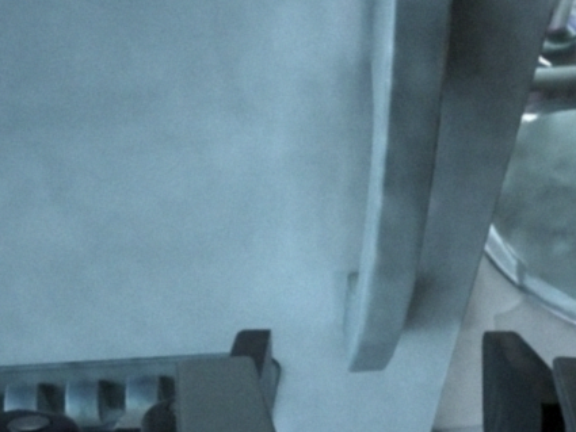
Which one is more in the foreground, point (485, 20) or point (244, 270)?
point (485, 20)
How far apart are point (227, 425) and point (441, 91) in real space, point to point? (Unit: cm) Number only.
8.9
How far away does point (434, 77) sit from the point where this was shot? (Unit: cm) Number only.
14.8
